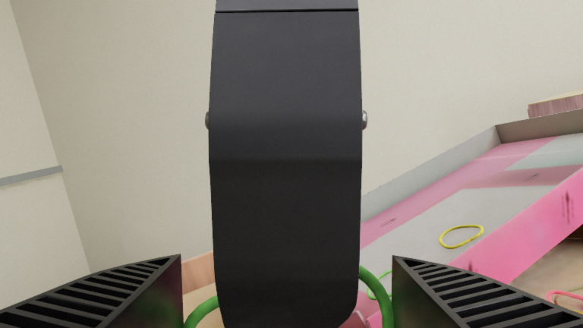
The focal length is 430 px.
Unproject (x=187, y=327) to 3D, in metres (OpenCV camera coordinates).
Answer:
(-0.024, 0.038, 0.098)

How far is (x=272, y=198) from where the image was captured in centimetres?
7.7

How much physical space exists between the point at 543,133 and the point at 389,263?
349 mm

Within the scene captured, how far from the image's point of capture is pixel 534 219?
11.75 inches

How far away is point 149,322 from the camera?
0.080 metres

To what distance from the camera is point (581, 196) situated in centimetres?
32.2

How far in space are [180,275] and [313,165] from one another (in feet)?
0.149

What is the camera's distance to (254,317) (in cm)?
8.6

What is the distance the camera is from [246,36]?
78 mm

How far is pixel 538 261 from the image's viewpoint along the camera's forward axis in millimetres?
344

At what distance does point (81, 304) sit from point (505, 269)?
0.275 m

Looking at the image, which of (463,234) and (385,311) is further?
(463,234)

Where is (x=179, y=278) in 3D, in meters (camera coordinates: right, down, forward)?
(-0.026, 0.026, 0.097)

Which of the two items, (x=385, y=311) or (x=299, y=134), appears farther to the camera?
(x=385, y=311)

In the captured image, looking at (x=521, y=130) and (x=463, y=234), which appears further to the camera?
(x=521, y=130)

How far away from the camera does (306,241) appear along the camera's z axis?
78 millimetres

